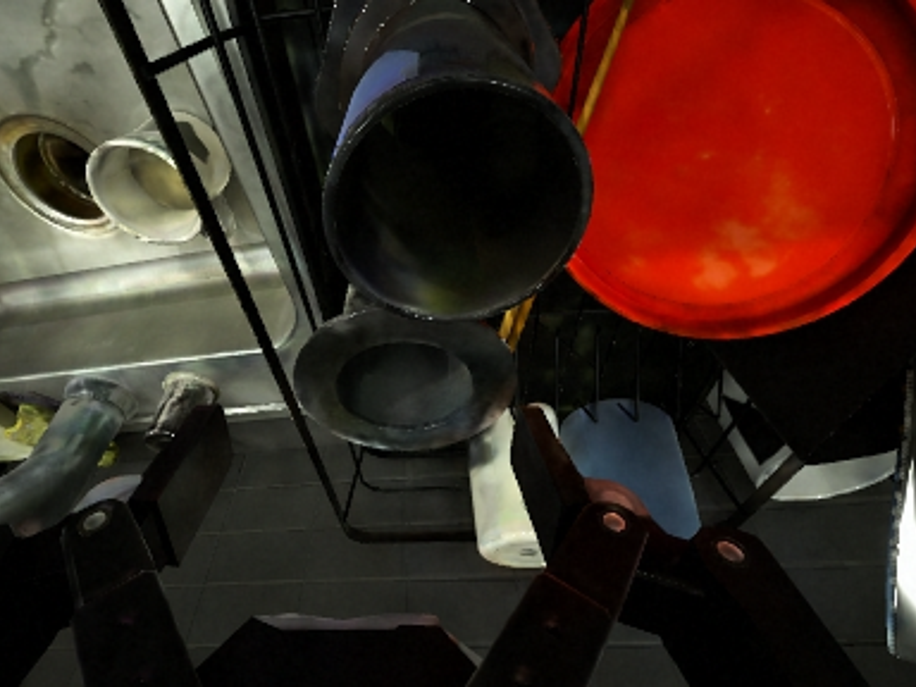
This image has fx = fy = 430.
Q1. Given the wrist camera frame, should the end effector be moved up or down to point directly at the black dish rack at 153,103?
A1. up

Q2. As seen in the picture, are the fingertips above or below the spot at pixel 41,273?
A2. Below.

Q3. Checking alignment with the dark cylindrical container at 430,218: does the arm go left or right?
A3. right

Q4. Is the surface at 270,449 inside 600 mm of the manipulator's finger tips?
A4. Yes.

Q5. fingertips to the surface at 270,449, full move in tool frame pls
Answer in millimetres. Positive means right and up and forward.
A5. [-140, -259, +274]

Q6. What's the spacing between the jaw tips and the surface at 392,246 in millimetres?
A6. 52

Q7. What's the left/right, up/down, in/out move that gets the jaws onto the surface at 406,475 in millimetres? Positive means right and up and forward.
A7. [+17, -245, +218]

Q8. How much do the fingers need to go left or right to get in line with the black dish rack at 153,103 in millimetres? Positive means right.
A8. -67

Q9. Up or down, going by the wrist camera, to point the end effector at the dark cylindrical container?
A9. up

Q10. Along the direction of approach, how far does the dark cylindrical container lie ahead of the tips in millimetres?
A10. 53

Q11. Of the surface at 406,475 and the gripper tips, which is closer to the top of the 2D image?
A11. The gripper tips.

